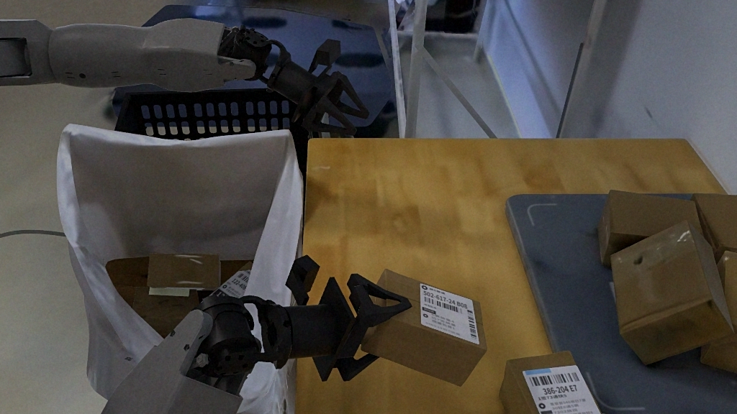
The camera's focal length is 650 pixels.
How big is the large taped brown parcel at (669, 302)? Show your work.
Real size: about 18.4 cm
Edge pixels: (647, 237), (686, 351)
Apparent size = sqrt((686 - 647)^2 + (351 - 237)^2) = 120 px
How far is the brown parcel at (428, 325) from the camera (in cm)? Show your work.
Real size: about 10.5 cm
Edge pixels: (413, 369), (441, 289)
Apparent size = sqrt((441 - 413)^2 + (369 - 289)^2) = 85 px
Depth = focal length * real size / apparent size = 650 * 10.5 / 85 = 80.3 cm
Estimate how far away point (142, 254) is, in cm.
147.0
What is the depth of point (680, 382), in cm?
91.5
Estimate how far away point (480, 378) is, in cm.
93.1
